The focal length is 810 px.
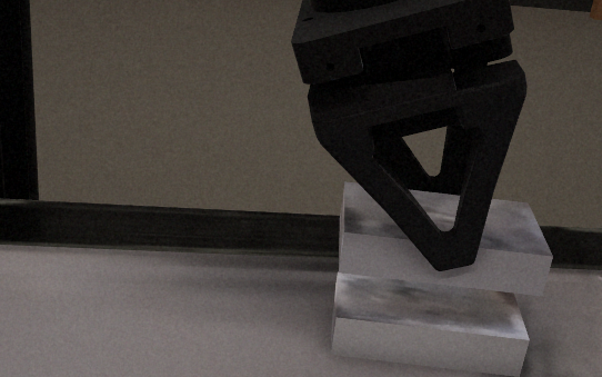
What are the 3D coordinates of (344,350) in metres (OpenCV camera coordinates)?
(0.018, 0.066, 0.328)

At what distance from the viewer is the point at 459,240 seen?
0.945 ft

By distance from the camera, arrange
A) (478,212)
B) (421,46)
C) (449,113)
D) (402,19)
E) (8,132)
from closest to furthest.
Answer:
1. (402,19)
2. (449,113)
3. (478,212)
4. (421,46)
5. (8,132)

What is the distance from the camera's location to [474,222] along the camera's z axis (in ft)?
0.931

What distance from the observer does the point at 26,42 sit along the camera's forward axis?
533 mm

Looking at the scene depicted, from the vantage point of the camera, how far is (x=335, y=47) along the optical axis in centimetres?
23.8

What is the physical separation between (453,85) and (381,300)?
4.66 inches

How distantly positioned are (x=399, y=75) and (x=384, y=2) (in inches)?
0.91

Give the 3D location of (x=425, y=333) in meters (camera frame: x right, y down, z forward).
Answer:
(0.050, 0.058, 0.322)

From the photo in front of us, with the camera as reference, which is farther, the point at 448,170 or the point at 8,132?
the point at 8,132

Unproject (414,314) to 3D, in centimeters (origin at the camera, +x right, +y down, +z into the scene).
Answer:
(4.7, 5.1, 32.9)

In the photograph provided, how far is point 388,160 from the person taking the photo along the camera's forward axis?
331 mm

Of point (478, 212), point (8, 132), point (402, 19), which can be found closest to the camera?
point (402, 19)

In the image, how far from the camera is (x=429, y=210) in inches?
12.56

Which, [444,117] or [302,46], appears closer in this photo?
[302,46]

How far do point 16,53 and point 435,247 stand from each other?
342 millimetres

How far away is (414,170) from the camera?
332 millimetres

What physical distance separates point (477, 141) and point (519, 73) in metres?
0.028

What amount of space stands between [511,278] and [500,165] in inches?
2.11

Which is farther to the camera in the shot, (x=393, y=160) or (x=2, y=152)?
(x=2, y=152)

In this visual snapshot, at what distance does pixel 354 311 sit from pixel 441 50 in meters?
0.109

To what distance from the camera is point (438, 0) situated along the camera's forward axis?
23.9 centimetres

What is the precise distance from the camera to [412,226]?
0.285 meters
